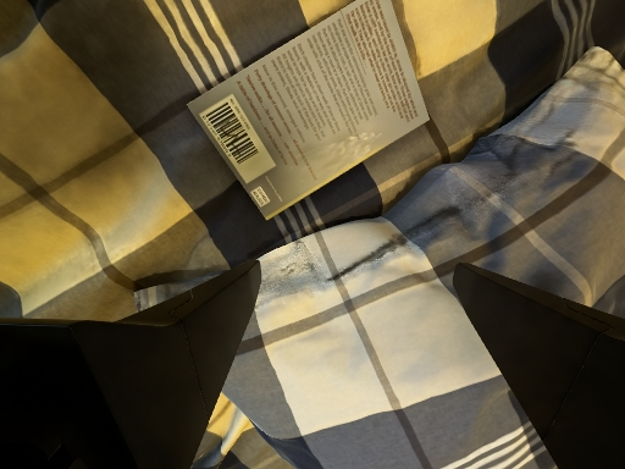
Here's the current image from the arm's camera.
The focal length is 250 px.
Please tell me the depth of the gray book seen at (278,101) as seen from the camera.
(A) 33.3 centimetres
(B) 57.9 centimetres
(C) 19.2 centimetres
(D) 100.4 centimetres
(C)

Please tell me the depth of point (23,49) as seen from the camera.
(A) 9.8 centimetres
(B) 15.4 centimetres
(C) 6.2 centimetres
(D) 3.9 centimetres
(B)

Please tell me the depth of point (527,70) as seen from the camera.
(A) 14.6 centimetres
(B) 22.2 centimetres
(B)

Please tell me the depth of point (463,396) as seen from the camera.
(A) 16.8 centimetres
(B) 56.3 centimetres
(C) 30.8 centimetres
(A)

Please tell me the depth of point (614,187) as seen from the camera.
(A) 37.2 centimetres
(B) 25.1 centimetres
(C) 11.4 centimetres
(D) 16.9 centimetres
(D)

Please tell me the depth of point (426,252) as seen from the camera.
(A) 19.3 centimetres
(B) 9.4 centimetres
(A)

